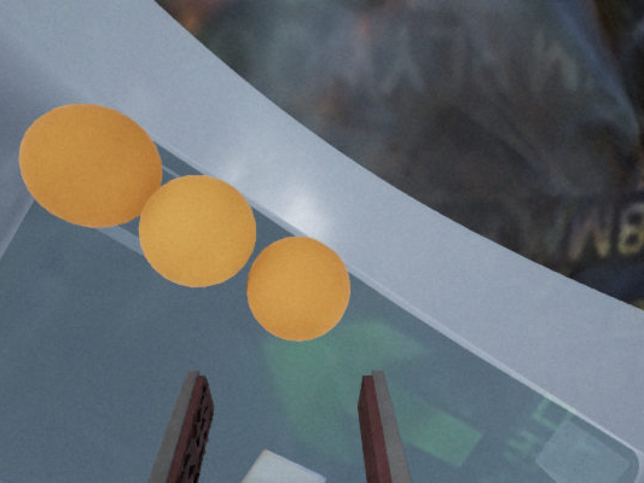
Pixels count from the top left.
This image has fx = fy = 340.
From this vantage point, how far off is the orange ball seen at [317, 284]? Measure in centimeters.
11.4 centimeters
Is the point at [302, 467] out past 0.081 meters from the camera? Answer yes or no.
Yes
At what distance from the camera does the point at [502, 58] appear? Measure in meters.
0.175 meters
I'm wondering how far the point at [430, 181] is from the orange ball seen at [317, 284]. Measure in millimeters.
98 millimeters
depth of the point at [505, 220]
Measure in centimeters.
19.2 centimeters
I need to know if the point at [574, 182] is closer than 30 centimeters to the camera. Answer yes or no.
Yes
